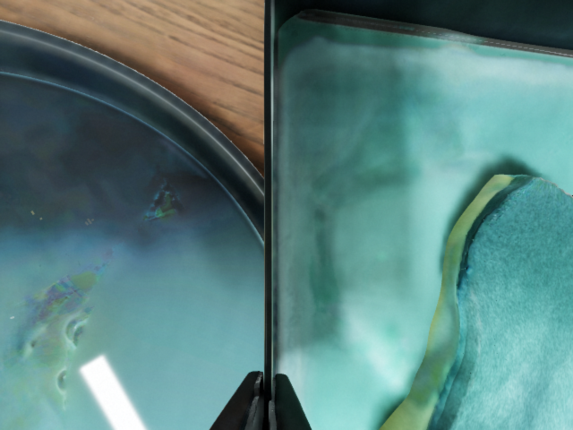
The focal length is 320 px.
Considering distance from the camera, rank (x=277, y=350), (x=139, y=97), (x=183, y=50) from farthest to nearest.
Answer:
(x=183, y=50) > (x=139, y=97) > (x=277, y=350)

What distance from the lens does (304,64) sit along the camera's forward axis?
112 millimetres

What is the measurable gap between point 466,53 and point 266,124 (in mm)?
101

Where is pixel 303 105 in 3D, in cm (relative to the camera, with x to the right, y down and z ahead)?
(0.6, -3.8, 11.2)

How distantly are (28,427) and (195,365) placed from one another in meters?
0.08

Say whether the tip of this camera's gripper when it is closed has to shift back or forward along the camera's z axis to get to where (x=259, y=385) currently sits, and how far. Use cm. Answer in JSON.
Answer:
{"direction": "back", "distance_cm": 1.8}

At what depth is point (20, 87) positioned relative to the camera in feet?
0.53

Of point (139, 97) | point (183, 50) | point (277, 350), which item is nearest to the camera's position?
point (277, 350)

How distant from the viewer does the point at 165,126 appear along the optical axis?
16.8 cm

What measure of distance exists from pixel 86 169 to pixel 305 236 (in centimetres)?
12.6

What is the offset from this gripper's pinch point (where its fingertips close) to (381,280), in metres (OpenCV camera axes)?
(0.038, -0.026, 0.023)

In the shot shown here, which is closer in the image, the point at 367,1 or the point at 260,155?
the point at 367,1

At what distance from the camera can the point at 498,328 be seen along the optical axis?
0.325 feet

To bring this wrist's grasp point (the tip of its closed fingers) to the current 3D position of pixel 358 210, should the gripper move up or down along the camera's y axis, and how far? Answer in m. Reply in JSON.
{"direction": "up", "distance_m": 0.050}

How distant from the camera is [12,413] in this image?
0.495 ft

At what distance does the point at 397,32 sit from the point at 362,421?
13.9 cm

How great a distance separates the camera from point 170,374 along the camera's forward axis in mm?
165

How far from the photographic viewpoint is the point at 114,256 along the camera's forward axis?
164mm

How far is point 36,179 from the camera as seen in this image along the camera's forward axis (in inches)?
6.31

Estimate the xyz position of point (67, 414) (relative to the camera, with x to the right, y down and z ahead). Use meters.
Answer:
(-0.105, 0.096, 0.155)

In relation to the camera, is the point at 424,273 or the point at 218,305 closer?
the point at 424,273

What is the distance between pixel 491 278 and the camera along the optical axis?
10.1 cm

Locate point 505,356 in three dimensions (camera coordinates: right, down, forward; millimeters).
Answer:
(67, 43, 98)

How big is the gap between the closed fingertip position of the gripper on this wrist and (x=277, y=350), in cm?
1.7

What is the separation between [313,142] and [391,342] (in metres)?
0.07

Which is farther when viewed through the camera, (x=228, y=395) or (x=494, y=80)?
(x=228, y=395)

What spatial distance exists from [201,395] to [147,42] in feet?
0.63
